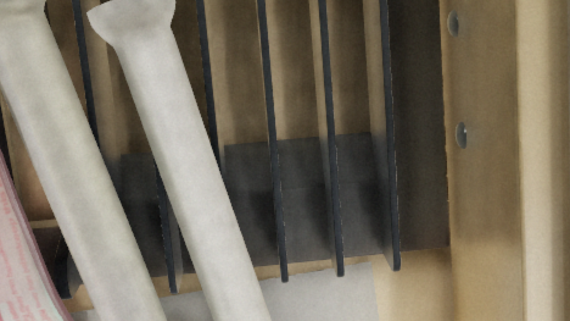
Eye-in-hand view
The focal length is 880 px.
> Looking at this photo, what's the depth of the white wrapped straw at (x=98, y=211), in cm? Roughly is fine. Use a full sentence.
In this image, the depth of the white wrapped straw at (x=98, y=211) is roughly 24 centimeters.
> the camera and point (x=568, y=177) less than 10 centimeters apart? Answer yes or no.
no
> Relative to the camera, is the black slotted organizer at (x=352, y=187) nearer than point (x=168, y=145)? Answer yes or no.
no
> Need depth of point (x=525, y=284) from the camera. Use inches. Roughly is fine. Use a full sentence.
The camera is separated from point (x=525, y=284) by 9 inches.
